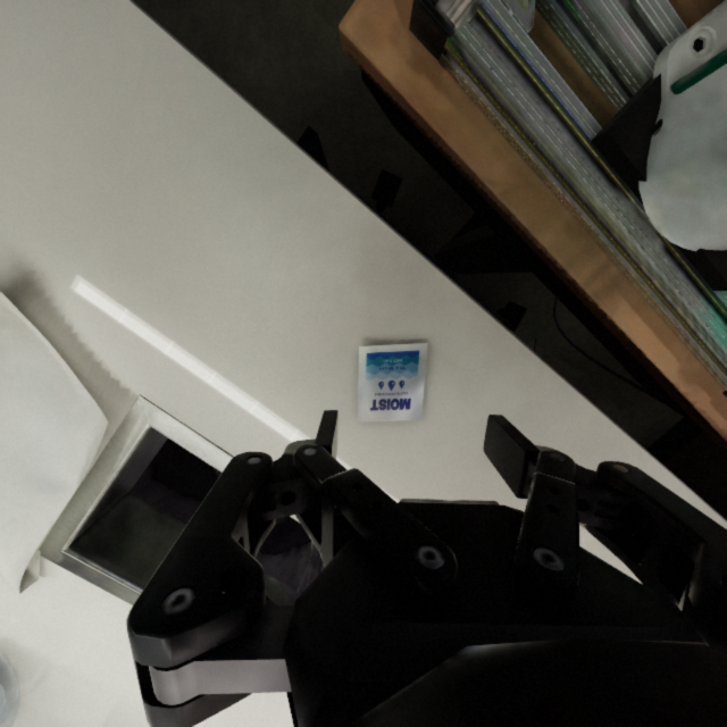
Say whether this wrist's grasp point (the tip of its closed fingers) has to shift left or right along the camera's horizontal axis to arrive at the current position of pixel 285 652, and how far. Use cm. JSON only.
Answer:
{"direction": "left", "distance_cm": 3.9}

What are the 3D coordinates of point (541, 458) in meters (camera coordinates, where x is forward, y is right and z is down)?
(0.112, 0.065, 0.035)

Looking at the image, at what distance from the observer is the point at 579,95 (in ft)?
0.85

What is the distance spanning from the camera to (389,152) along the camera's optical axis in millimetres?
935

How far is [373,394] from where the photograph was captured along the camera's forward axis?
219 millimetres

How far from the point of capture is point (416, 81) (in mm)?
259

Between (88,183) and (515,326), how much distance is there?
101.7cm

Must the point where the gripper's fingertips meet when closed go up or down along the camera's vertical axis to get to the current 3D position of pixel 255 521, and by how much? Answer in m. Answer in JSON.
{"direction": "down", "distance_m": 0.022}

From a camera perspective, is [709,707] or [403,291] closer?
[709,707]

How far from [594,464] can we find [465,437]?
0.343 ft

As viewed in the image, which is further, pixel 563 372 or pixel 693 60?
pixel 563 372

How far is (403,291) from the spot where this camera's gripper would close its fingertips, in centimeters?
8.9

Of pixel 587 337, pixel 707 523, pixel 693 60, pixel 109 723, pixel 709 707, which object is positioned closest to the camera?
pixel 709 707

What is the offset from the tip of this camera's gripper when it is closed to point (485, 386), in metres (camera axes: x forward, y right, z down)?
(0.055, 0.064, -0.015)

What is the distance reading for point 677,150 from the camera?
0.21 m

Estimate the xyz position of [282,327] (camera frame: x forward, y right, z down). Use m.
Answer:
(0.213, -0.056, -0.025)

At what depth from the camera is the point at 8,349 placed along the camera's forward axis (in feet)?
0.71

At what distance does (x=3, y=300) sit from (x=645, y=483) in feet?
1.13

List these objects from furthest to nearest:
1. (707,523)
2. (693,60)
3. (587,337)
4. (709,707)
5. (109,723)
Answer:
(587,337) → (109,723) → (693,60) → (707,523) → (709,707)

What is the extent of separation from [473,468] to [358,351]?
130mm

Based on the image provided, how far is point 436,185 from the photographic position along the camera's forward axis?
95.7cm

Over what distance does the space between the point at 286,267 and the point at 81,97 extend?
0.15 metres

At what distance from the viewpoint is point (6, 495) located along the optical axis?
0.774ft

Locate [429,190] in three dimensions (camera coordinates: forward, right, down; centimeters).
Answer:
(96.1, 20.8, -54.3)

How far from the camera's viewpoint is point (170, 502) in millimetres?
570

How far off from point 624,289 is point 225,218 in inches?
14.21
